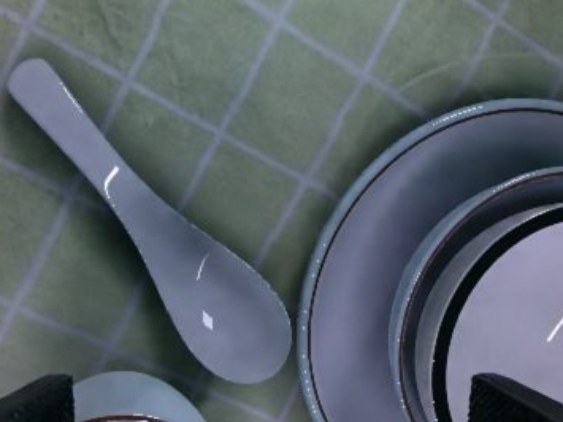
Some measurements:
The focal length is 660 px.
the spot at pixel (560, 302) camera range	0.27 metres
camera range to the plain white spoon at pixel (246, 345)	0.25 metres
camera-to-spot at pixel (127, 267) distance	0.26 metres
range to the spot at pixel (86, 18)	0.24 metres
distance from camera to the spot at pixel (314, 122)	0.26 metres
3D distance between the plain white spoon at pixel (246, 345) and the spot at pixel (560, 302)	0.13 metres
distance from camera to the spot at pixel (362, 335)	0.27 metres
